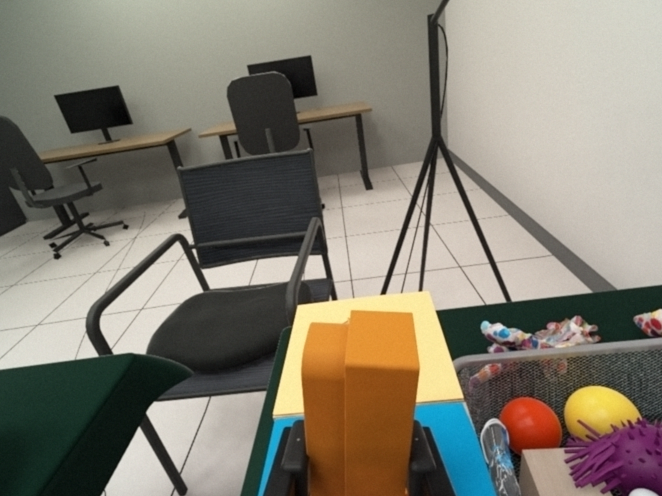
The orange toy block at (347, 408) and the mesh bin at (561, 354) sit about 312 mm from each other.
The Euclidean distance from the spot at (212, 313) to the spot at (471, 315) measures 793 mm.
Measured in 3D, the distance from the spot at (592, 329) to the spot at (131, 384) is 628 mm.
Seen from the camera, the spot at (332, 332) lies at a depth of 138 mm.
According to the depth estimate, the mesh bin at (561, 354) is 349 mm from the camera.
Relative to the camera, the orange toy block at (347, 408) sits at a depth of 130 mm.
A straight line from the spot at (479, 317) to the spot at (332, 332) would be 456 mm long.
